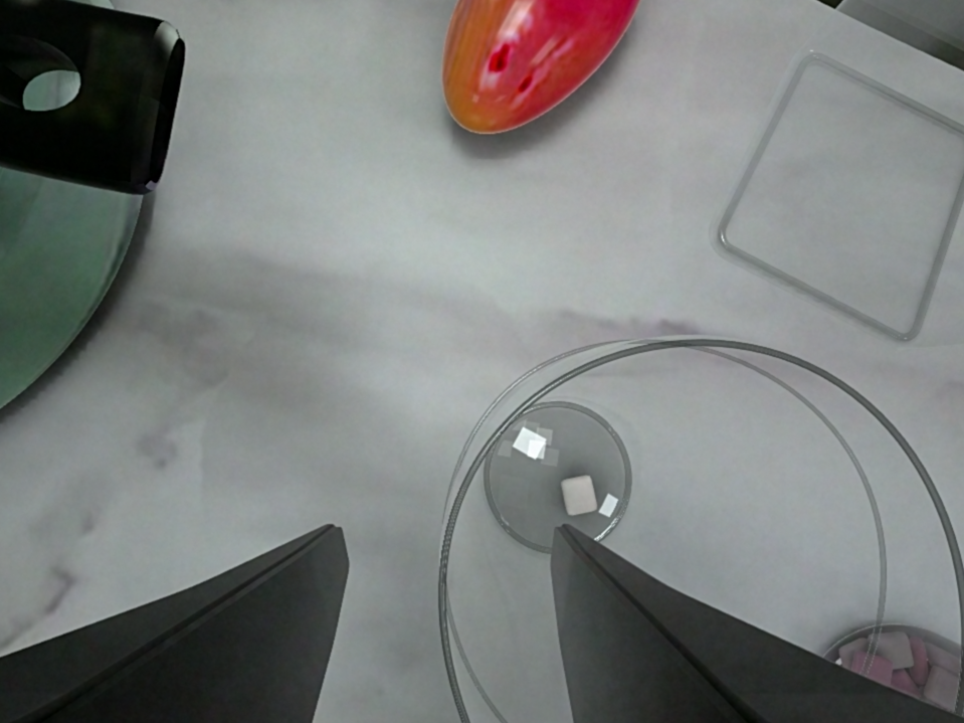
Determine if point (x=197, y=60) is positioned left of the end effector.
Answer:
yes
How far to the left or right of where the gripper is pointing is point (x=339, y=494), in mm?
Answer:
54 mm to the left
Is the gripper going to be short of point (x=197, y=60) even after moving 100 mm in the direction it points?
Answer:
yes
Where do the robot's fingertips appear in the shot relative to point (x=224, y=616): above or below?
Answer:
above
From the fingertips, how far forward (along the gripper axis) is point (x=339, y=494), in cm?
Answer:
10.0 cm
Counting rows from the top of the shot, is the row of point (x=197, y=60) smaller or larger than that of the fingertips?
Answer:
smaller
